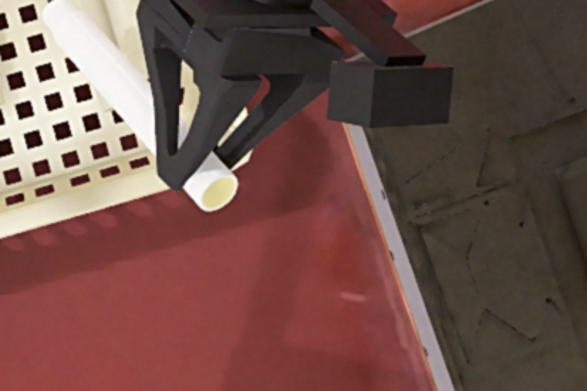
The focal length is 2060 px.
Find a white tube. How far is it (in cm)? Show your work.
Location: (117, 86)
Endpoints: (94, 86), (126, 58)
Size in the image = √((126 − 94)² + (86 − 58)²) = 43 px
True size ≈ 1.9 cm
Distance from the camera = focal length × true size / size in the image = 2060 × 1.9 / 43 = 91.0 cm
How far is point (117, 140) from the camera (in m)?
1.026
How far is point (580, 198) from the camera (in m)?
1.493
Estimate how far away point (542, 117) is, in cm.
153.7
